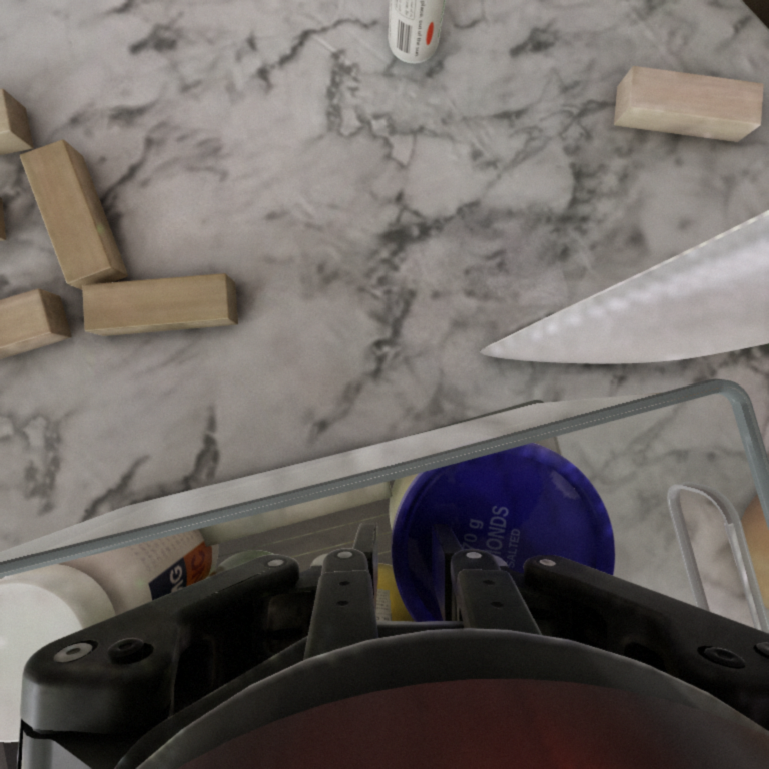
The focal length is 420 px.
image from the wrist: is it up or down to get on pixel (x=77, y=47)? up
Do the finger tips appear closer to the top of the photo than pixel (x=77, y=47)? no
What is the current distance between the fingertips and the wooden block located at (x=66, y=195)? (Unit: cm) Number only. 24.8
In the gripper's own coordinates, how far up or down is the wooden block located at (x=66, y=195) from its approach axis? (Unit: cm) 16.6 up
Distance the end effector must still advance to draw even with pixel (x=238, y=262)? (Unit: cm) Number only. 7.0
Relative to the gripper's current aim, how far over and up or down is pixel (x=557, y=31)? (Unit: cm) 9.7 to the right; 28.0 up
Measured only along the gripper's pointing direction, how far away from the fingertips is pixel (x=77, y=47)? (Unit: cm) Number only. 6.8
